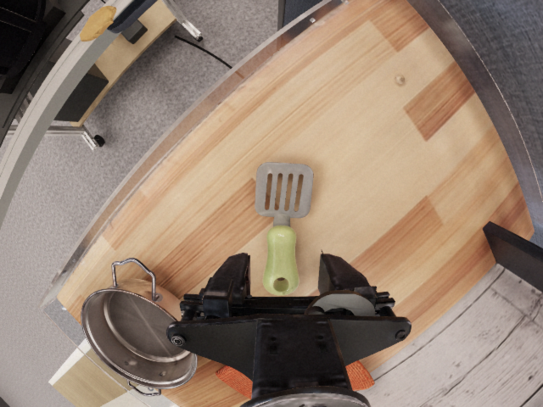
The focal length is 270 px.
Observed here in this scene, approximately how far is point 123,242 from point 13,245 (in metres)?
1.247

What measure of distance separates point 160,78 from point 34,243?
86.0 cm

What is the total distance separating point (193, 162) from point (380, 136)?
12.4 centimetres

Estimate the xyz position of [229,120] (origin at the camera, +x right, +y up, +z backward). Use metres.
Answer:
(-0.026, 0.052, -0.166)

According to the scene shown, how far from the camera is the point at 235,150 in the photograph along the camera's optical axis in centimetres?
17.0

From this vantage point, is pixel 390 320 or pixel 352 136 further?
pixel 352 136

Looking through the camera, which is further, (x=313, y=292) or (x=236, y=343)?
(x=313, y=292)

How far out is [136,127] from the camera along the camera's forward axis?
0.743m

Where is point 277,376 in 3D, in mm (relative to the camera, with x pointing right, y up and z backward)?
(2, -49, -67)

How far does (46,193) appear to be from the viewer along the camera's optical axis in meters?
0.786

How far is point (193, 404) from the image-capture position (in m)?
0.221

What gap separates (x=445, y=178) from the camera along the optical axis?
0.565 ft

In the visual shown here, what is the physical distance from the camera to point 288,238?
6.51 inches

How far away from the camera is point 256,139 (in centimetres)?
16.8

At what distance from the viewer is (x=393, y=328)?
0.317 ft

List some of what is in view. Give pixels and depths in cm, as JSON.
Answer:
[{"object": "spatula", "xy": [282, 240], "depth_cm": 16.5}, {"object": "silver metal pot", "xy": [114, 311], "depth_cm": 19.5}]

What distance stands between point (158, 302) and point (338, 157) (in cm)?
15.5

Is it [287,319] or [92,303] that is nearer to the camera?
[287,319]
